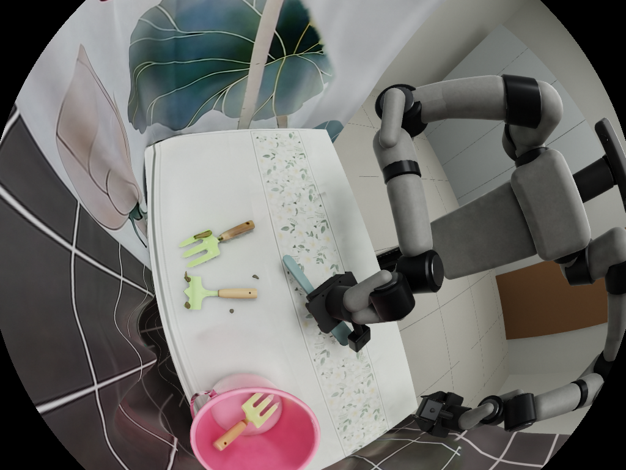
> Need depth of the green hand rake near [195, 296] from the camera.
Approx. 41.5 centimetres
> Need depth of the yellow green hand fork near [252, 414] from the camera.
Approx. 33.5 centimetres
> Need depth of the grey blue scrubbing brush near [292, 264] from the camera.
Approx. 45.2 centimetres
> Need depth of the spot at pixel [225, 379] from the camera.
Approx. 35.6 centimetres
> Need depth of the spot at pixel [428, 344] from the camera.
Approx. 145.5 centimetres
